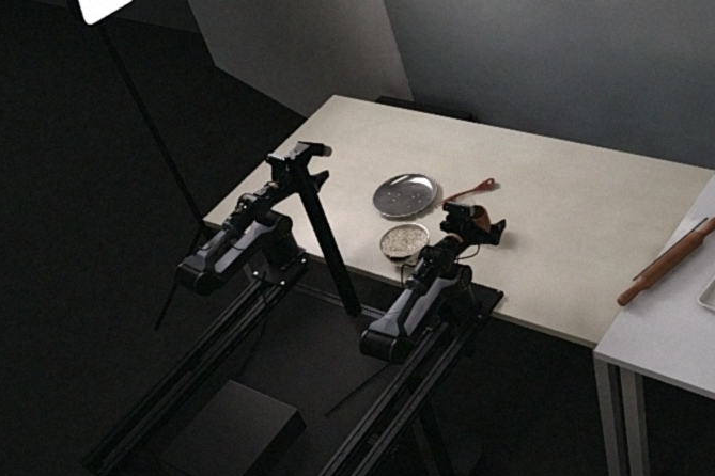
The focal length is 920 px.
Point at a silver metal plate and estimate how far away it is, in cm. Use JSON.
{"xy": [405, 194], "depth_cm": 272.0}
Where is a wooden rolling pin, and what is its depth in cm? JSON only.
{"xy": [682, 250], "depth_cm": 226.3}
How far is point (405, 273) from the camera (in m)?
2.48
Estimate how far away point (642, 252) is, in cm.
236.1
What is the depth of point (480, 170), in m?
2.73
